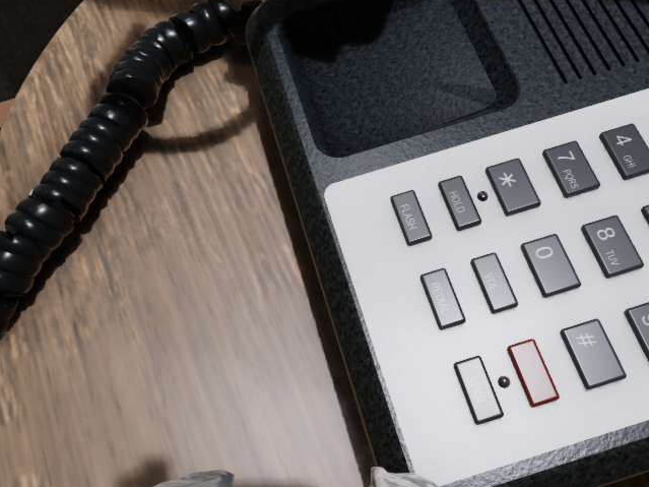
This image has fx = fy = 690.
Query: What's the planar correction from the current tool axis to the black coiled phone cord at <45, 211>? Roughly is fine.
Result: 0.07 meters to the left; 0.04 meters up.
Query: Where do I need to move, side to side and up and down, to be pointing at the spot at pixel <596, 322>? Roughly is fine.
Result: 0.07 meters to the right; 0.02 meters up.
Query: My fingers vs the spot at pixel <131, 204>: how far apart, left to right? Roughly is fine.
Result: 0.05 meters to the left.
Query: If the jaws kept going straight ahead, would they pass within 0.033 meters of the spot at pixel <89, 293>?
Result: No.
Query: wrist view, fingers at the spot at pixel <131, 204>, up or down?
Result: Up.
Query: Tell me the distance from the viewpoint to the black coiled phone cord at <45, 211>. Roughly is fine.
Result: 0.19 meters.
